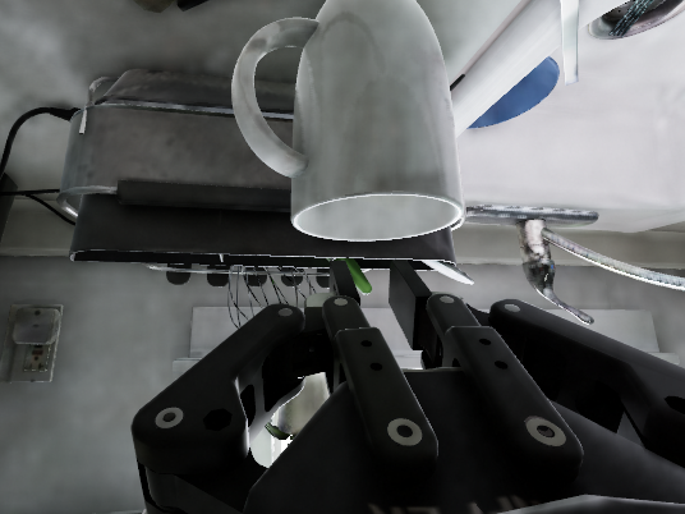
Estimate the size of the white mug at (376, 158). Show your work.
True size ≈ 14.7 cm
Edge pixels: (305, 18), (415, 236)
Size in the image = √((415 − 305)² + (236 − 18)²) = 244 px
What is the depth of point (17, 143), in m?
0.442
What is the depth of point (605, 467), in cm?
6.9
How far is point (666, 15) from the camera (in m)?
0.507
